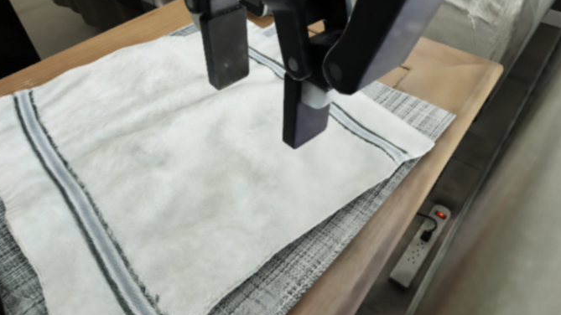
depth from camera for the power strip at (410, 257)
A) 905 mm
B) 576 mm
A
What's the depth of the point at (455, 186) in this frame?
A) 1101 mm
B) 3507 mm
C) 1965 mm
A
For this image, determine the depth of the point at (75, 269).
A) 401 mm
B) 680 mm
C) 139 mm
D) 236 mm
D
How far away from the viewer does the point at (33, 173) sit?
A) 293 mm
B) 159 mm
A
